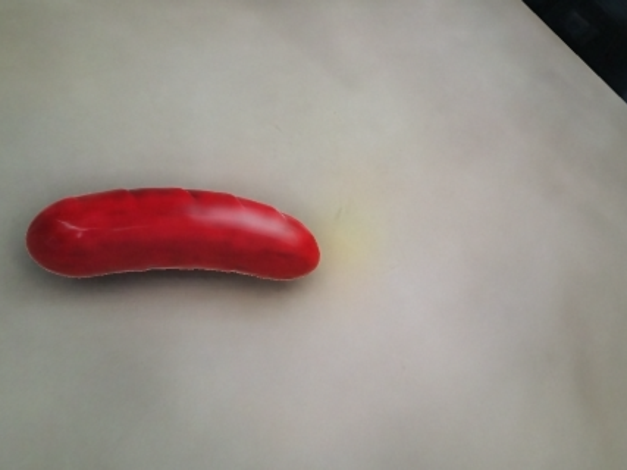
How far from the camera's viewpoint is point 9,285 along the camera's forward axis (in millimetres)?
130

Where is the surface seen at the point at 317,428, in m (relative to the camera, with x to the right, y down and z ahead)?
(0.002, 0.070, 0.150)

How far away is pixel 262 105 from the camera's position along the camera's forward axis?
0.214m

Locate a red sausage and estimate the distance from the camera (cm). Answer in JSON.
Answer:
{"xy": [251, 235], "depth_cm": 14.3}

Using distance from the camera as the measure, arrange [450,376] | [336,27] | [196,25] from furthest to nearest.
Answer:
[336,27] → [196,25] → [450,376]

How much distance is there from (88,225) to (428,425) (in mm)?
146

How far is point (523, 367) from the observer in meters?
0.207

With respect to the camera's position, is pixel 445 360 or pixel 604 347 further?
pixel 604 347

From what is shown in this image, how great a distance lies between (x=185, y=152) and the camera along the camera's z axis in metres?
0.181

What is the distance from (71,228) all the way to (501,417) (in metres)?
0.189

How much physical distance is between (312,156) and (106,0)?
0.123m

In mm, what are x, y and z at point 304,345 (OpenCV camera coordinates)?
(-3, 44, 162)

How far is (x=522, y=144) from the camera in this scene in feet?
1.034

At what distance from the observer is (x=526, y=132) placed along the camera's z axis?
1.074 ft

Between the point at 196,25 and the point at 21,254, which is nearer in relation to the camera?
the point at 21,254

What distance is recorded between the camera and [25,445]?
0.114m

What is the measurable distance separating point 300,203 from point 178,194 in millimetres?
68

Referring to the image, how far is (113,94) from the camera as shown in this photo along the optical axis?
0.586 ft
